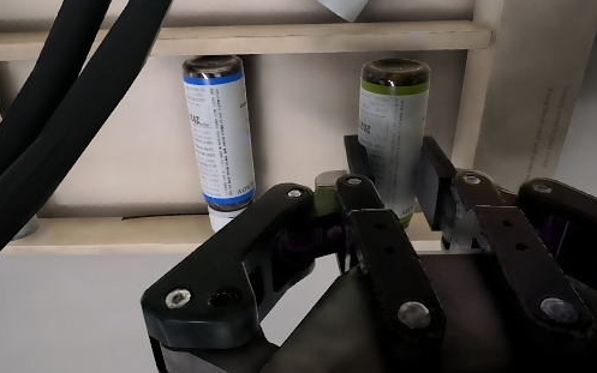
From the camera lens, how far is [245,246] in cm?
10.3

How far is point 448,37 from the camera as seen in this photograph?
0.151 metres

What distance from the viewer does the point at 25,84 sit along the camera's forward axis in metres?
0.061

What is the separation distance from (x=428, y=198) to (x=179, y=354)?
9.8 centimetres

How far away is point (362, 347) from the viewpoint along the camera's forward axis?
0.078 meters

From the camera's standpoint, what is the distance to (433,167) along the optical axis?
143mm

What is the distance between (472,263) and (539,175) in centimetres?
10.2

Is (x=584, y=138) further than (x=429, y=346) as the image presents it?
Yes

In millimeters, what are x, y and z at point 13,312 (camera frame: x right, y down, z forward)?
(-171, 76, 259)

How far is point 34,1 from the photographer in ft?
0.561

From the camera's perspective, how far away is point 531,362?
0.074 m

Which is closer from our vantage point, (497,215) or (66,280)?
(497,215)

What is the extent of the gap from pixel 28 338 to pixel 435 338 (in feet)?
0.931

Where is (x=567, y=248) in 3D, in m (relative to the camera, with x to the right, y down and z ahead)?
(0.078, 0.018, 0.123)

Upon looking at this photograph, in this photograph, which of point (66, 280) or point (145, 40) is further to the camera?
point (66, 280)

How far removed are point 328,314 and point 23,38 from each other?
15.5cm

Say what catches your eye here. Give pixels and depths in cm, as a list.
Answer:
- white bottle (230,172): 17.9 cm

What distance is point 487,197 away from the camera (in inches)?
4.66
